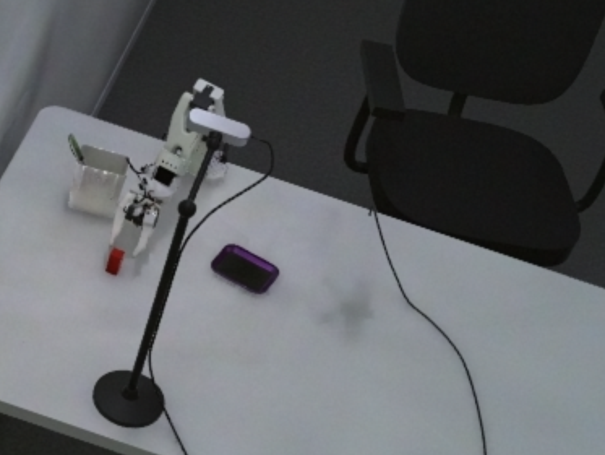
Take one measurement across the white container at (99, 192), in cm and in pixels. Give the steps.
Real size ≈ 11.1 cm
Edge pixels: (90, 212), (105, 149)
Size in the image = √((105 − 90)² + (212 − 149)²) = 65 px
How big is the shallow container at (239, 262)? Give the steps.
Real size ≈ 10.8 cm
Edge pixels: (217, 254), (272, 283)
Size in the image = √((272 − 217)² + (283 − 254)²) = 62 px
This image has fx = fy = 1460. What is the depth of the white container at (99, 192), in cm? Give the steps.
Depth = focal length × real size ÷ size in the image = 1460 × 11.1 ÷ 65 = 249.3 cm
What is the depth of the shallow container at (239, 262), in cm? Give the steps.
Depth = focal length × real size ÷ size in the image = 1460 × 10.8 ÷ 62 = 254.3 cm
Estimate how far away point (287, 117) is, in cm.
420.3
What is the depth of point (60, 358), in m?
2.239
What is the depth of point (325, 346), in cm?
240.4
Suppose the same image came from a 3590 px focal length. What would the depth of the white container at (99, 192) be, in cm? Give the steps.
Depth = focal length × real size ÷ size in the image = 3590 × 11.1 ÷ 65 = 613.1 cm
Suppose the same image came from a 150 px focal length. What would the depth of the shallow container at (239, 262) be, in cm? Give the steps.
Depth = focal length × real size ÷ size in the image = 150 × 10.8 ÷ 62 = 26.1 cm
